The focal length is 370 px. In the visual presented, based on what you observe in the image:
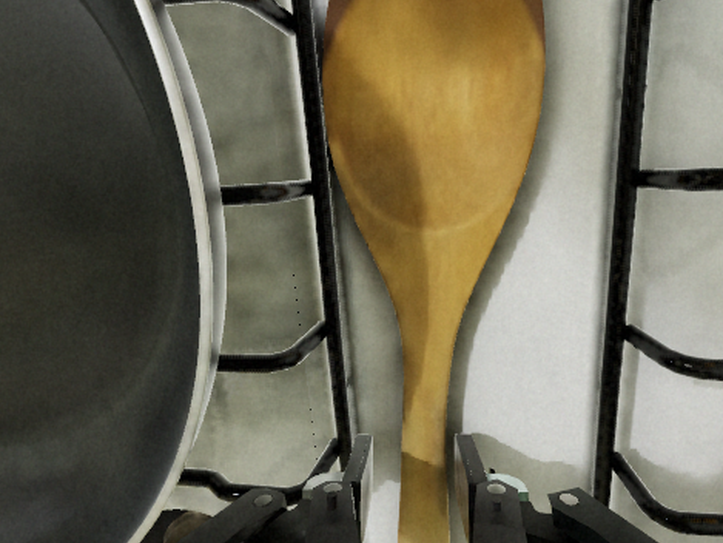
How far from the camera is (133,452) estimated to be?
14.1cm

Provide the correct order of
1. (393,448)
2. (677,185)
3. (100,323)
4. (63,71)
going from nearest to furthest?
(677,185) → (63,71) → (100,323) → (393,448)

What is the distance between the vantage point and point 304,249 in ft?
0.586

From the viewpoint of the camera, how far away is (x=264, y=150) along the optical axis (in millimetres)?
171

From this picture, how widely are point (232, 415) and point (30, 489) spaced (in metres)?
0.077

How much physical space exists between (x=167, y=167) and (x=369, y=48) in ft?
0.239

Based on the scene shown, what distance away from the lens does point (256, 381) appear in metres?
0.206

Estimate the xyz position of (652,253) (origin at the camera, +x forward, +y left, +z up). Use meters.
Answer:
(0.141, -0.124, 0.007)

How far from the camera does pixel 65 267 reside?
14.1cm

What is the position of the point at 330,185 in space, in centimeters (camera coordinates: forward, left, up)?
(14.7, 1.0, 3.4)

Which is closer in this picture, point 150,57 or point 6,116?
point 150,57

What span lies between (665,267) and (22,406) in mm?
261

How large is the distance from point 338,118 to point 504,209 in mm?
63

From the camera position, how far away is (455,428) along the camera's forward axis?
6.18 inches

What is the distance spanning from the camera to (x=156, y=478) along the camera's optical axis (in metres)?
0.121

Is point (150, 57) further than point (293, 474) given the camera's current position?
No

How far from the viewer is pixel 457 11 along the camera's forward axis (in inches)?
4.39

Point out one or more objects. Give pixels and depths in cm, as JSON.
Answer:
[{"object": "wooden spoon", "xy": [449, 73], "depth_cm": 11.9}]
